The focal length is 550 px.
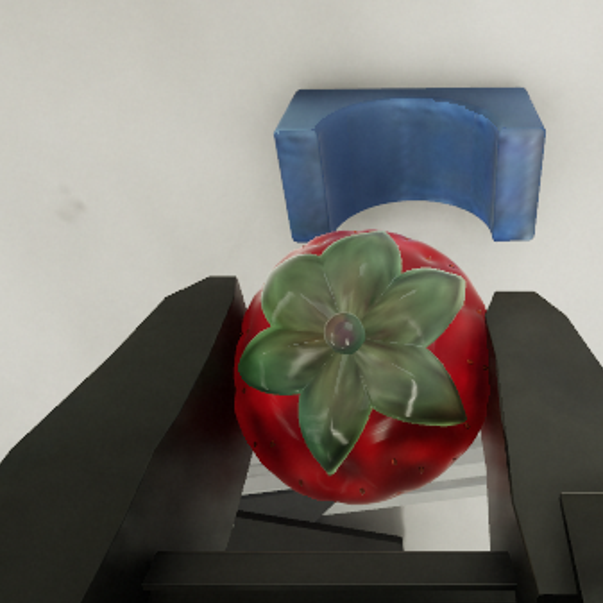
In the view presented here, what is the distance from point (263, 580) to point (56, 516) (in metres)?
0.020

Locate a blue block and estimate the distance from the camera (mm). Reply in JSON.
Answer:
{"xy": [335, 172], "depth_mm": 133}

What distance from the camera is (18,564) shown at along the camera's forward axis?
59 millimetres

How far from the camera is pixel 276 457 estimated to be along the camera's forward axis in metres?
0.079

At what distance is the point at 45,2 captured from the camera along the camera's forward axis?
0.470ft

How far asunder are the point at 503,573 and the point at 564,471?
0.038 ft

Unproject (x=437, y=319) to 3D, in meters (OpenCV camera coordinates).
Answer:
(0.018, 0.002, 0.072)

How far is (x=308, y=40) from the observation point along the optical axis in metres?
0.134

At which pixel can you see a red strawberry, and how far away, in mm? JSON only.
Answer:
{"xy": [340, 408], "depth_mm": 71}

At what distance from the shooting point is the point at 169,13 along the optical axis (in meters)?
0.138

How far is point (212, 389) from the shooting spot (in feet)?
0.255

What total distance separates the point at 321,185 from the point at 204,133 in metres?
0.047

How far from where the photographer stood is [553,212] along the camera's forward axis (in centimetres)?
15.0

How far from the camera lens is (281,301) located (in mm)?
78

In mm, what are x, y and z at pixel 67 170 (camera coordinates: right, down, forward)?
(-63, -39, 174)

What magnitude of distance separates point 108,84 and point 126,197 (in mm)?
34
